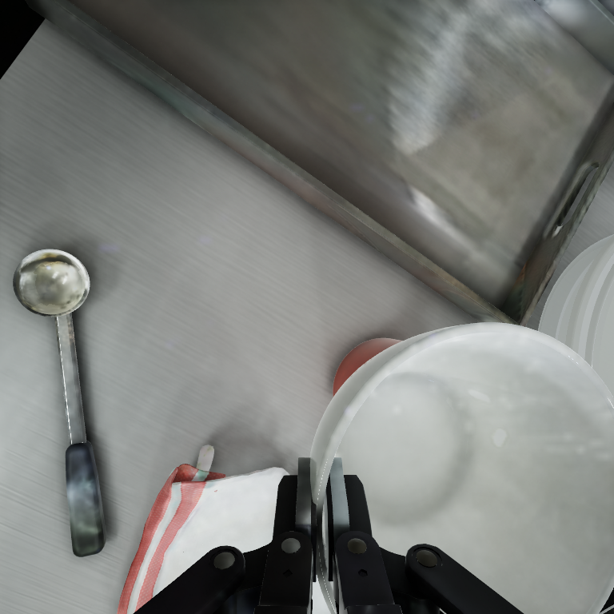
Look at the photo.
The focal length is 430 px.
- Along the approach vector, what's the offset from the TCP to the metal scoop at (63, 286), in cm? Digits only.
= 13.9
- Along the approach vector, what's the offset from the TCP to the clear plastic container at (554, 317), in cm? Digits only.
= 19.5
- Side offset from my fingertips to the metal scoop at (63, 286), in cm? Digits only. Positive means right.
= -16.7
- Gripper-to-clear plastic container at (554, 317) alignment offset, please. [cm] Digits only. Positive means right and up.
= (19.8, 0.6)
